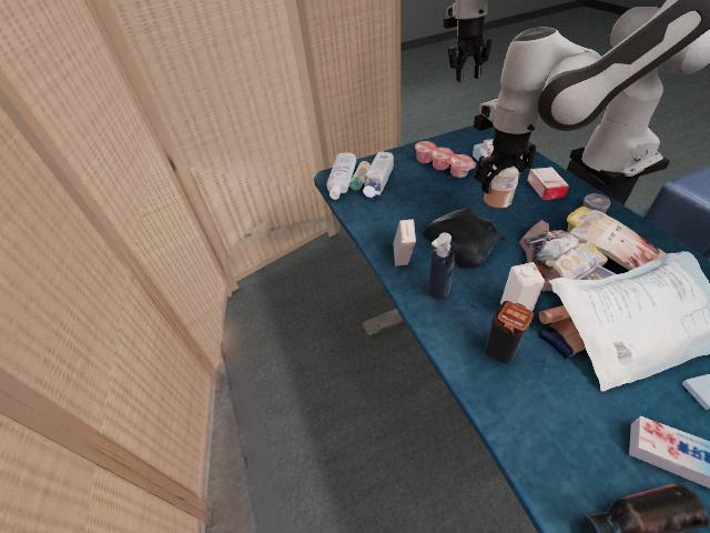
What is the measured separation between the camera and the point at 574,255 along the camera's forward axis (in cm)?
82.3

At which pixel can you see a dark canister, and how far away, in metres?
[511, 323], 0.677 metres

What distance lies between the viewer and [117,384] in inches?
35.62

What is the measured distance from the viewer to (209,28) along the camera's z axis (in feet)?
4.125

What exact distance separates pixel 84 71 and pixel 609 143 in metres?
1.444

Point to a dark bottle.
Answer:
[655, 515]

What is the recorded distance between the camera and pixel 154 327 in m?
1.140

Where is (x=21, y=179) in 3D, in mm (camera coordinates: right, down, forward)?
(-647, -169, 733)

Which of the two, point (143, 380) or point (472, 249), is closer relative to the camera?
point (472, 249)

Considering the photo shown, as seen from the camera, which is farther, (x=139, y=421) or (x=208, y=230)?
(x=208, y=230)

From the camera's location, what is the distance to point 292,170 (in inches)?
69.52

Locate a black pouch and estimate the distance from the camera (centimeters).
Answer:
[479,231], 94.4 centimeters

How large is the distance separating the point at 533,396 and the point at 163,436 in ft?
3.199

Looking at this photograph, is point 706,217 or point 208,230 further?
point 208,230

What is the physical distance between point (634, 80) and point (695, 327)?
0.467 meters

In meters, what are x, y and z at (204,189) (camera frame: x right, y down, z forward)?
(-0.620, -0.318, 1.559)

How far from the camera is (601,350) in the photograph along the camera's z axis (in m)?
0.705

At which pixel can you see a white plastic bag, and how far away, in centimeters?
(617, 337), 71.1 centimeters

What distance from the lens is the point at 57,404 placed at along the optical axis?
712 mm

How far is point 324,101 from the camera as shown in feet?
5.453

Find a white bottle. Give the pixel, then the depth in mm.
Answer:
[384,167], 1177 mm

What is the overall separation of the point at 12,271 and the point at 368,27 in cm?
149.7
